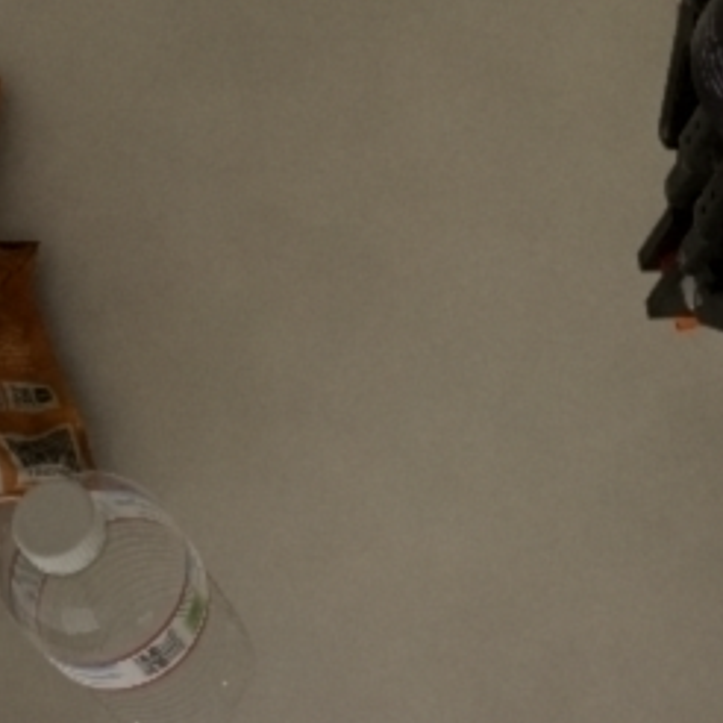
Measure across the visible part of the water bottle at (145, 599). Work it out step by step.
True size ~ 6.0 cm
Endpoints: (62, 669), (199, 555)
Apparent size = sqrt((199 - 62)**2 + (669 - 555)**2) = 178 px
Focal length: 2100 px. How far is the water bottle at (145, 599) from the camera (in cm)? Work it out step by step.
Depth = focal length * true size / apparent size = 2100 * 6.0 / 178 = 70.8 cm
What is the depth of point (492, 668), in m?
0.843
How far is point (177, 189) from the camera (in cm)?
95.9
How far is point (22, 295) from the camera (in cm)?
92.2
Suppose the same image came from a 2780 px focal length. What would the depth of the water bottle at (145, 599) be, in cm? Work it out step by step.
Depth = focal length * true size / apparent size = 2780 * 6.0 / 178 = 93.7 cm
